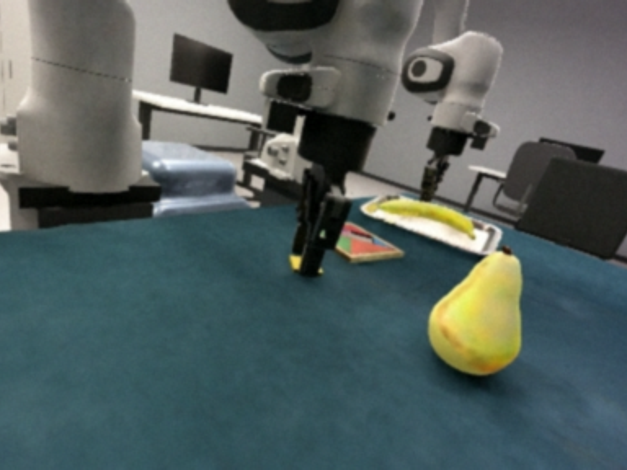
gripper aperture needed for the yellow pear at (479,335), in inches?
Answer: ~3.3 inches
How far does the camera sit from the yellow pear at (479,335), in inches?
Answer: ~10.4 inches
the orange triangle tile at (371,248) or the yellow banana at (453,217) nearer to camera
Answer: the orange triangle tile
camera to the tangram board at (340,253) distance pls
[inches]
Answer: ~18.6 inches
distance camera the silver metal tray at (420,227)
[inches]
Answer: ~27.4 inches
